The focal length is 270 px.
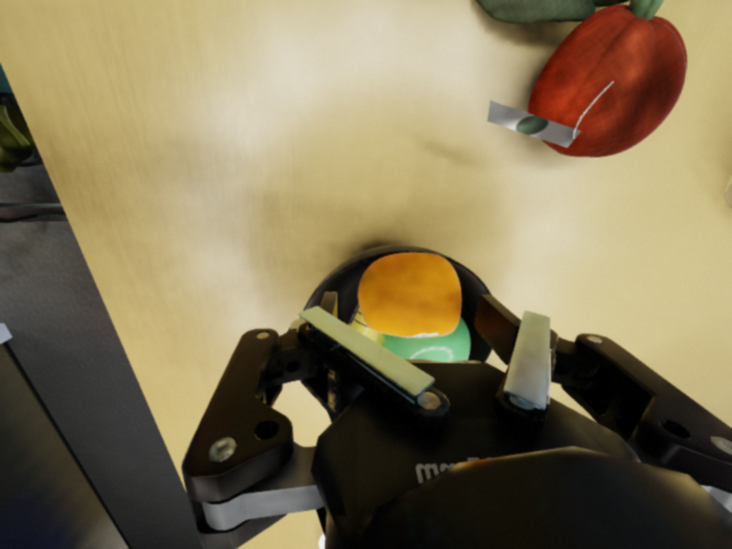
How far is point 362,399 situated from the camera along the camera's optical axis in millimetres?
81

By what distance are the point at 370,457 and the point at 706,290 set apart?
17.64 inches

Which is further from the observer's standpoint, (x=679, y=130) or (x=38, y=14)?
(x=679, y=130)

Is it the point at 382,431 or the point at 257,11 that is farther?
the point at 257,11

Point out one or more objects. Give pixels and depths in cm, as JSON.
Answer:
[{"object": "orange fruit", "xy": [425, 302], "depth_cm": 15.7}]

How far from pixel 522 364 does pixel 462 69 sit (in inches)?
8.57

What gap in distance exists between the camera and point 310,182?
0.763ft

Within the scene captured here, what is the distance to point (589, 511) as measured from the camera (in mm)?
32

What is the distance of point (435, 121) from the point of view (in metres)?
0.22

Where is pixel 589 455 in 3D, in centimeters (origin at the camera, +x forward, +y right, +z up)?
(4.0, 3.3, -2.7)

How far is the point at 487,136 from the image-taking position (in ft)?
0.73

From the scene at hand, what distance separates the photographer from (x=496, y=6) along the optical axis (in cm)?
17.6

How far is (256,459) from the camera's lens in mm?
61

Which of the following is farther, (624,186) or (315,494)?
(624,186)

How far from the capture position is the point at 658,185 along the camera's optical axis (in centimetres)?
24.6

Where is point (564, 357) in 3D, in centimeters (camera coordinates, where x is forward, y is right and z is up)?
(11.3, 8.3, -3.5)

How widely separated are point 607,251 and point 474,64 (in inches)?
8.82

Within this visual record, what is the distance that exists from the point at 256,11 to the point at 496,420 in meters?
0.27
